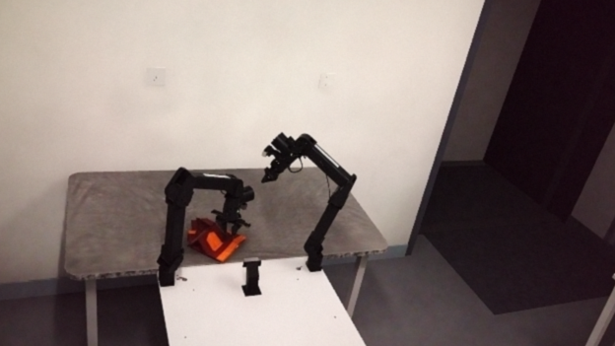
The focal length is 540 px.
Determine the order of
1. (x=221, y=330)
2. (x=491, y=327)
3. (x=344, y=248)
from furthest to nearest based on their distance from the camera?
(x=491, y=327)
(x=344, y=248)
(x=221, y=330)

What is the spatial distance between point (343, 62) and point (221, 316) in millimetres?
1504

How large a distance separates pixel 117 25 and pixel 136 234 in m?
0.909

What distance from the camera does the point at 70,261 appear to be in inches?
81.34

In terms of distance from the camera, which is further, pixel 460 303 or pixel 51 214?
pixel 460 303

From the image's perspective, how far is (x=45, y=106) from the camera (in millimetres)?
2420

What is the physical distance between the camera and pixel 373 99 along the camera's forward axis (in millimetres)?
3025

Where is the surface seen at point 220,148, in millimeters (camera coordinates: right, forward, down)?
(-457, 2840, -129)

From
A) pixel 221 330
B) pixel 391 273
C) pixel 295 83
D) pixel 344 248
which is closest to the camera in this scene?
pixel 221 330

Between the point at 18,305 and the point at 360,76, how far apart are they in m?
2.163

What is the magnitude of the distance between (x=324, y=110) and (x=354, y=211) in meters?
0.591

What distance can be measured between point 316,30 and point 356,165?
88.1cm

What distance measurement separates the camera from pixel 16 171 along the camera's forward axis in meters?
2.518

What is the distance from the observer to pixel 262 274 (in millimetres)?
2186

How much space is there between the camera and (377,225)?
11.618ft

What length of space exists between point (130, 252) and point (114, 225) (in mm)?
204

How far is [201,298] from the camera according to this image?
2.007m

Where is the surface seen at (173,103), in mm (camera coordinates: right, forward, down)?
(-647, 2624, -339)

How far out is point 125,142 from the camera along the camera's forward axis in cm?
263.8

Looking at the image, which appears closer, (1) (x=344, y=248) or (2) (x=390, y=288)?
(1) (x=344, y=248)

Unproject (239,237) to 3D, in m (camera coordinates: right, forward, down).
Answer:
(-0.299, 2.364, 0.280)

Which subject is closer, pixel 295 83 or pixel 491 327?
pixel 295 83

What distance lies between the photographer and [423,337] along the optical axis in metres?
3.112
